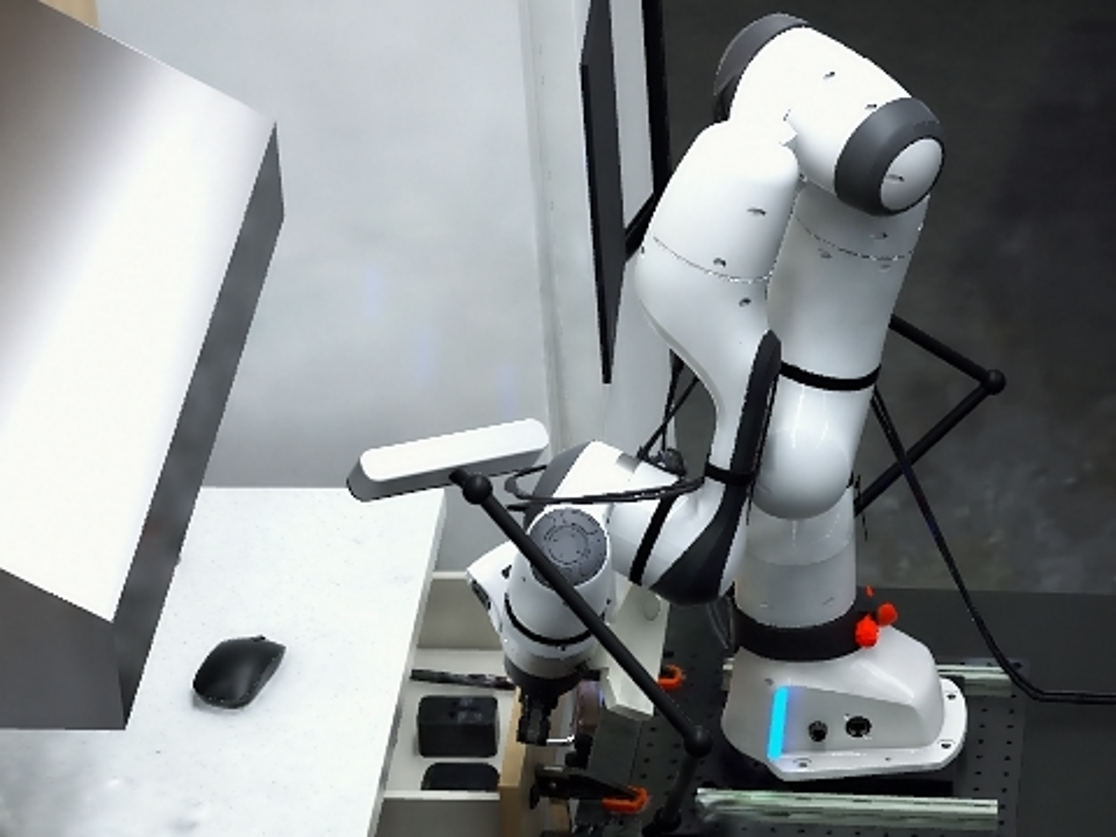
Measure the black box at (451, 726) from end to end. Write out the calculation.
Actual span ≈ 7.9 cm
Edge pixels: (416, 726), (499, 726)
Span in the image = 499 − 416 = 83 px
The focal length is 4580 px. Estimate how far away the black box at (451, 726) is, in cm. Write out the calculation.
Distance = focal length × actual span ÷ span in the image = 4580 × 7.9 ÷ 83 = 435.9 cm
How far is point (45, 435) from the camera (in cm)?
327.4
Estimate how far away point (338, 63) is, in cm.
436.9
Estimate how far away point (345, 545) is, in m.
4.436
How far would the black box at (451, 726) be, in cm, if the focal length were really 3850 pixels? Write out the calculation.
Distance = focal length × actual span ÷ span in the image = 3850 × 7.9 ÷ 83 = 366.4 cm
